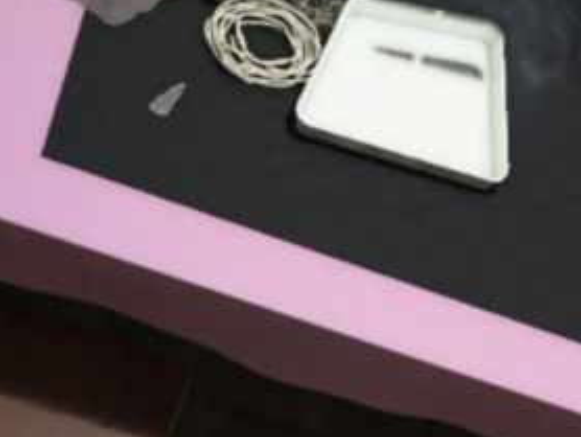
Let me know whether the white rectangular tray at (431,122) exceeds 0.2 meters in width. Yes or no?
No.

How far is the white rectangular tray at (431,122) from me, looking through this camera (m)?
1.30

